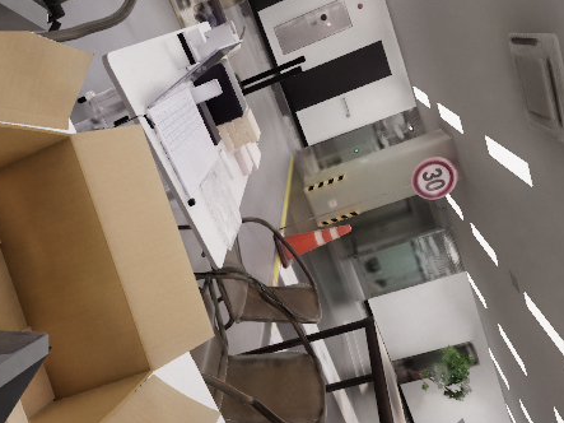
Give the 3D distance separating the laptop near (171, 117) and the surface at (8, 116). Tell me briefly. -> Roughly 90.8 cm.
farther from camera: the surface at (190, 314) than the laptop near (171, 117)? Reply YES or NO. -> NO
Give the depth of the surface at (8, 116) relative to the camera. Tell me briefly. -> Somewhere near 32.2 cm.
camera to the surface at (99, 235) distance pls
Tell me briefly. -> Depth: 39.7 cm.
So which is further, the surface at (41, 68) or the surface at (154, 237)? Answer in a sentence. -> The surface at (154, 237) is farther.
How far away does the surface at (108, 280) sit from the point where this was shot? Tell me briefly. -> 39.9 cm or so.
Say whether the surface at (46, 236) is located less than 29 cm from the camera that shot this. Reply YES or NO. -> NO
